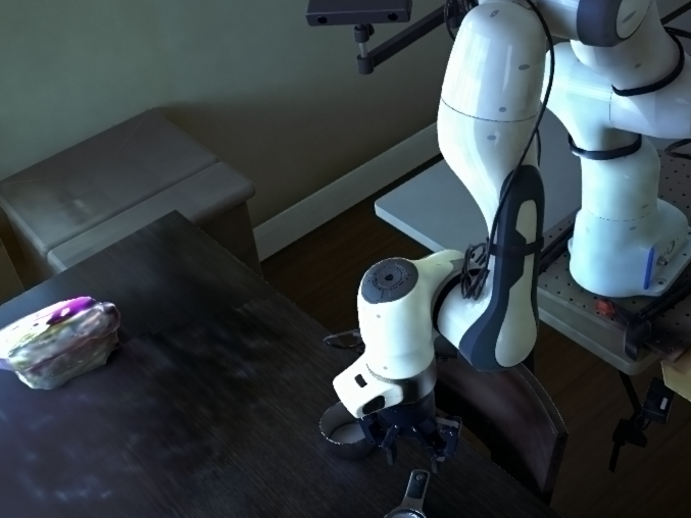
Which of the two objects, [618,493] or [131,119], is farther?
[131,119]

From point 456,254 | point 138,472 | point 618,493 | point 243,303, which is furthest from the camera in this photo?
point 618,493

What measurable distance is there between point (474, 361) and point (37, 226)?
139.8 cm

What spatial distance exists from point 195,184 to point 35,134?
47.0 cm

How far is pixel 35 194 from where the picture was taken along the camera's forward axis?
91.63 inches

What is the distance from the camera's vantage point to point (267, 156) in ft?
9.673

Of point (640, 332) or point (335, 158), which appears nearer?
point (640, 332)

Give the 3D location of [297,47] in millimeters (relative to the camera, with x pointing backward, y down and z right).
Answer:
(-2834, -621, -141)

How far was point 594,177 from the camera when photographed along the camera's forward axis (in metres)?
1.410

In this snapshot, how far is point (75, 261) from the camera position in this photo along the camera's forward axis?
2.105 metres

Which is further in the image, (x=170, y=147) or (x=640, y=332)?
(x=170, y=147)

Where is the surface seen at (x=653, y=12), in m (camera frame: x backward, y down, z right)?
(-1.181, -0.301, 0.376)

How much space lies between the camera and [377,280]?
1143mm

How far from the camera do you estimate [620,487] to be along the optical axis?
7.491 ft

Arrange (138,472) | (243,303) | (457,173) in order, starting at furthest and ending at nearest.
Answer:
(243,303), (138,472), (457,173)

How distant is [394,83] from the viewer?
3156 mm

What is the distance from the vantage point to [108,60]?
246.3cm

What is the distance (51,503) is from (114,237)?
77.7 cm

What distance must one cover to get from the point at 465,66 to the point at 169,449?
85.0 cm

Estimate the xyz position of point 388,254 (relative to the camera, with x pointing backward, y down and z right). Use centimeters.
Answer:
(-304.9, -1.4, 13.5)

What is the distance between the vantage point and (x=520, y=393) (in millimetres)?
1442

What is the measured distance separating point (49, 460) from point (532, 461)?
0.778 meters

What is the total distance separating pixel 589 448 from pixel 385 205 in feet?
3.152
